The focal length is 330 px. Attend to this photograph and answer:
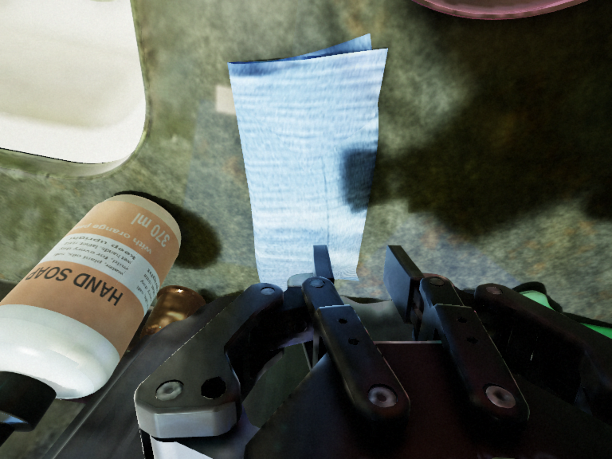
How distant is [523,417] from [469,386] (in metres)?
0.011

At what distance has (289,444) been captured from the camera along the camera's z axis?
0.067 m

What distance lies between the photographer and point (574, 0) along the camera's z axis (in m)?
0.134

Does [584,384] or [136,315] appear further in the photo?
[136,315]

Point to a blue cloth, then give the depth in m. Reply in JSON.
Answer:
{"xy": [278, 113], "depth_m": 0.185}

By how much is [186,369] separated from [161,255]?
16.3 centimetres

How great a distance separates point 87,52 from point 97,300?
0.285 meters

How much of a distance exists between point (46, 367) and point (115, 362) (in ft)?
0.115

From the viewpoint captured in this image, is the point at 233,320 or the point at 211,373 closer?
the point at 211,373

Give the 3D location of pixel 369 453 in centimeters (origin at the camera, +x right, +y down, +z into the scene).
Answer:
(1.2, 4.4, 6.5)

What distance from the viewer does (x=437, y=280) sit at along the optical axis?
12.6cm

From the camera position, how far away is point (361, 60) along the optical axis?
0.165 metres

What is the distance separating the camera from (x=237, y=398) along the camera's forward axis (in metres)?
0.076

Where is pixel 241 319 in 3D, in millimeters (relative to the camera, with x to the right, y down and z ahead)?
(-20, 28, 102)

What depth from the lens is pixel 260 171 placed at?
0.693 ft

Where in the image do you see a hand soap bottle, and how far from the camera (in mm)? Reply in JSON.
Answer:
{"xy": [83, 317], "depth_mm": 169}

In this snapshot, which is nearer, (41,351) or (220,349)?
(220,349)

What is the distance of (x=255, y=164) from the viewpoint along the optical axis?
0.685 feet

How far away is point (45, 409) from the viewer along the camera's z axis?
162 millimetres
